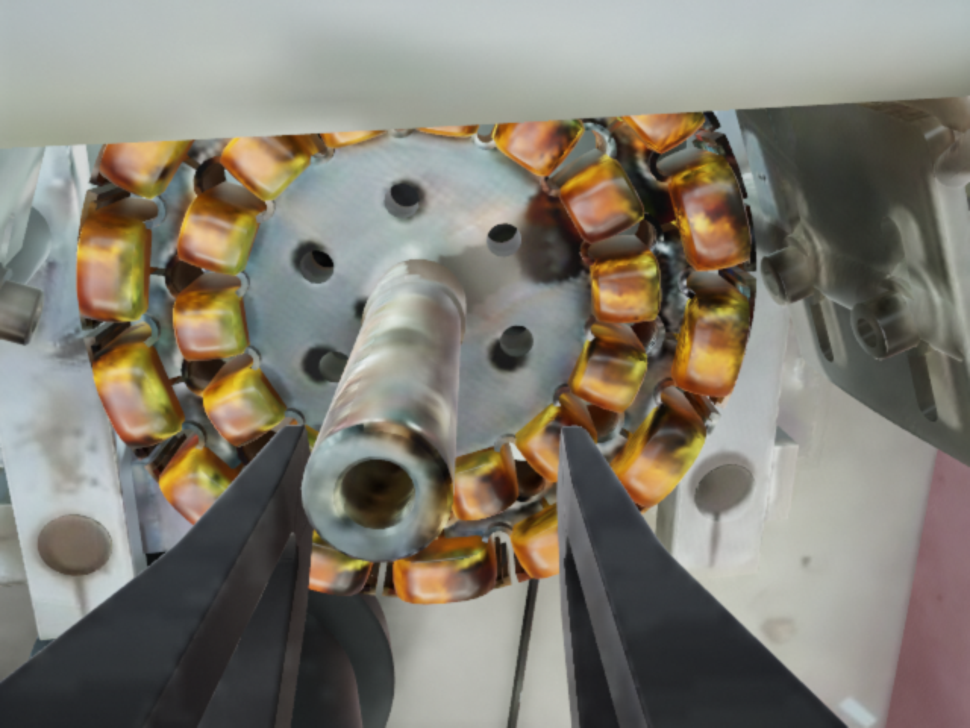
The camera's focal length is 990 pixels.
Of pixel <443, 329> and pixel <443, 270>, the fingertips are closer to pixel <443, 329>.
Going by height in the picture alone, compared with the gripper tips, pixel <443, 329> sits higher.
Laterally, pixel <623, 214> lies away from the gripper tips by 32 mm to the right.
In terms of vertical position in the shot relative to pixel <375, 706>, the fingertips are further up.
